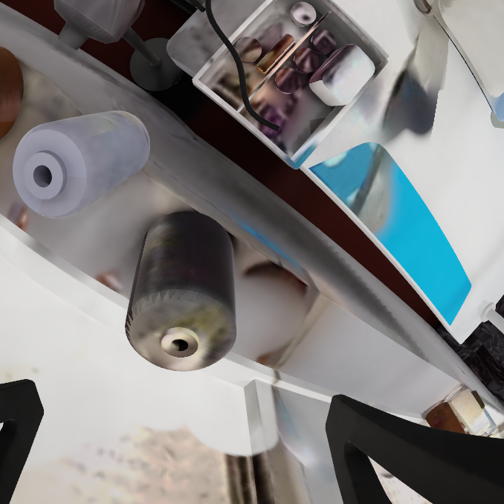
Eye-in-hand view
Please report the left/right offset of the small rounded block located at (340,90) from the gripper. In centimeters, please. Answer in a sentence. The TCP must translate sideways to align with the small rounded block located at (340,90), by 10.2cm to the right.
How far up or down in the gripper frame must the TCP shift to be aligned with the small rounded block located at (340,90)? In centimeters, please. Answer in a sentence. For the arm to point straight at the small rounded block located at (340,90), its up/down shift in the gripper's frame is 14.0cm up.
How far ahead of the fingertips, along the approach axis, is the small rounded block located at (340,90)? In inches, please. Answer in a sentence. Counting only the direction the gripper points, the small rounded block located at (340,90) is ahead of the jaw tips by 5.1in.
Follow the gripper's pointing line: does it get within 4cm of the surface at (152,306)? Yes
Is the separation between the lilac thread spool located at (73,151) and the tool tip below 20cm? Yes
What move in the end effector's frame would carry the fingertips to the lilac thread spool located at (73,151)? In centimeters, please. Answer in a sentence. In the gripper's own frame, the offset from the fingertips to the lilac thread spool located at (73,151) is 4.3cm to the left, 8.0cm up and 3.9cm forward.
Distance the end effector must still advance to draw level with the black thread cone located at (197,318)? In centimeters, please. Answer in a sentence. In the pointing direction, the distance still to close between the jaws and the black thread cone located at (197,318) is 6.9cm.
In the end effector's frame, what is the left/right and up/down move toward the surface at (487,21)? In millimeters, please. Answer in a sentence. Aligning the claw with the surface at (487,21) in the end effector's frame takes 245mm to the right and 219mm up.
